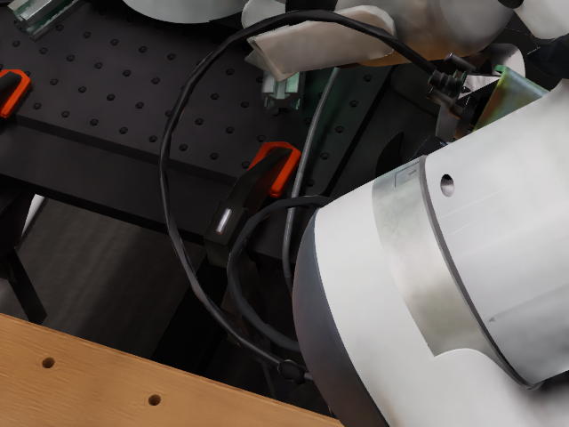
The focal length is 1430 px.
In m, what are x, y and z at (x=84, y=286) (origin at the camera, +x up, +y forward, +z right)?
(-0.105, 2.036, -0.286)

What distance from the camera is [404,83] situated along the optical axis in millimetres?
1046

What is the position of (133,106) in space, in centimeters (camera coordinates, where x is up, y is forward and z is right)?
(8.0, 106.5, -11.3)

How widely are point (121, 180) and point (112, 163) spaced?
0.018 meters

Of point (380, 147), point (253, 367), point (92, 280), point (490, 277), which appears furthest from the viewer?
point (92, 280)

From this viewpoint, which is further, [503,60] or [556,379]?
[503,60]

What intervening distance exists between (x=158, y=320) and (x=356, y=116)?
100.5cm

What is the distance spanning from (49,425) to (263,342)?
0.206 metres

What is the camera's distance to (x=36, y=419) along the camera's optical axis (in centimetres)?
91.5

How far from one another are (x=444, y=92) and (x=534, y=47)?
447 millimetres

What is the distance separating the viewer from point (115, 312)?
200.1cm

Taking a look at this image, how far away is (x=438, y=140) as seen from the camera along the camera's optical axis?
29.94 inches

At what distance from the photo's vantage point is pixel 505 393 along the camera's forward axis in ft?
1.631

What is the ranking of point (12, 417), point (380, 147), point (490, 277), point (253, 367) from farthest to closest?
point (253, 367)
point (380, 147)
point (12, 417)
point (490, 277)

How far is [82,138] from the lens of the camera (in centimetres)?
106.2

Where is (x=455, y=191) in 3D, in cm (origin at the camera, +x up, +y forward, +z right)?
(0.8, 49.8, 6.0)

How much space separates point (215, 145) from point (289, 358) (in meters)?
0.920

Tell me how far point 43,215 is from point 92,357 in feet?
3.978

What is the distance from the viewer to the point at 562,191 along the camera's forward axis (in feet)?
1.576

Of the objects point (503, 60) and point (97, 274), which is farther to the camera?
point (97, 274)

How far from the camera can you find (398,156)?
1007 mm

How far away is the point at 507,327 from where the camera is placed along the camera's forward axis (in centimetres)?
49.2

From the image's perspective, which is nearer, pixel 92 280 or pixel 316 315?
pixel 316 315
